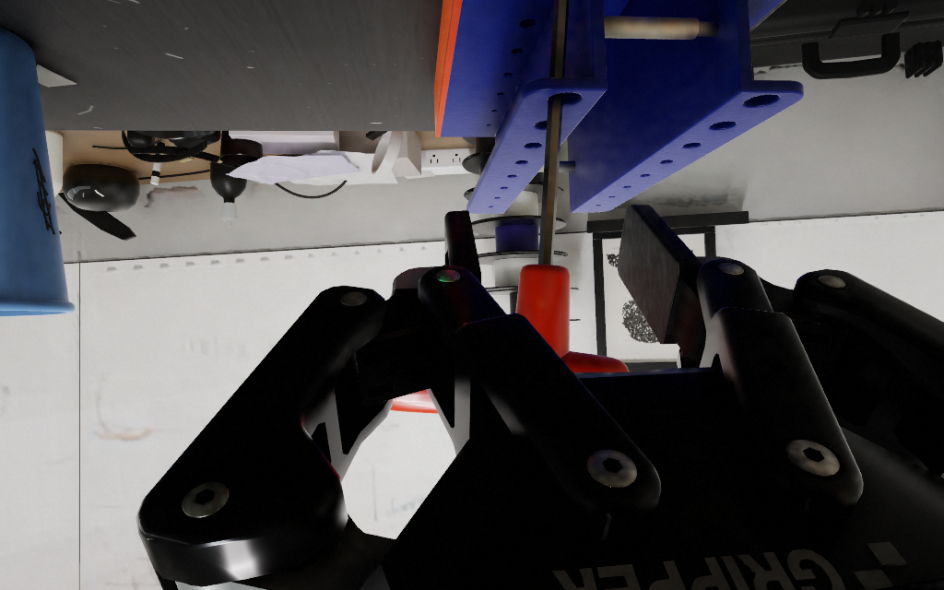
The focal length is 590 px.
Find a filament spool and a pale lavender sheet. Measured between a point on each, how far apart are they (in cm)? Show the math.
Filament spool: at (528, 230), depth ≈ 115.6 cm
Pale lavender sheet: at (286, 165), depth ≈ 109.0 cm
Difference across the image ≈ 47.1 cm
Depth difference = 115.6 - 109.0 = 6.6 cm
Total distance = sqrt(difference across the image^2 + depth difference^2) = sqrt(47.1^2 + 6.6^2) = 47.6 cm
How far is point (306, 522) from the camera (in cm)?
6.9
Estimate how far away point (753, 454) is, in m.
0.075
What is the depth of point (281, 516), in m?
0.069
